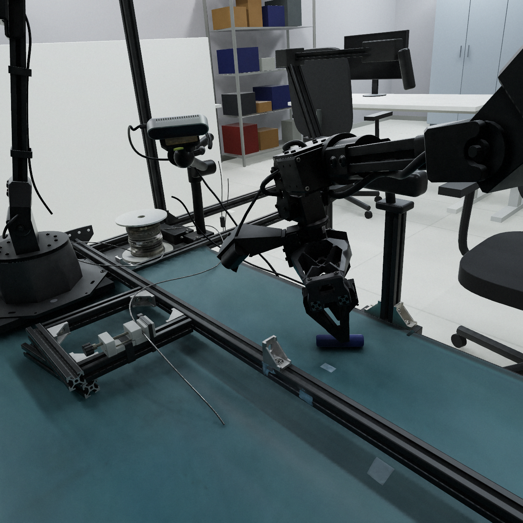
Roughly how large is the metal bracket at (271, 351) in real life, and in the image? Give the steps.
Physical size ≈ 3.8 cm
Endpoints: (264, 340), (282, 370)
Size in the image = sqrt((282 - 264)^2 + (370 - 340)^2) = 35 px
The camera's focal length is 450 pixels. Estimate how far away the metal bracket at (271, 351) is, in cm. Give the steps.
Distance = focal length * physical size / size in the image = 450 * 3.8 / 35 = 48.9 cm
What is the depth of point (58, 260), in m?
0.71
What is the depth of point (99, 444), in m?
0.47
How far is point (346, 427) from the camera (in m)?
0.44
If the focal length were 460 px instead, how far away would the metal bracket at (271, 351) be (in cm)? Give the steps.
Distance = focal length * physical size / size in the image = 460 * 3.8 / 35 = 49.9 cm
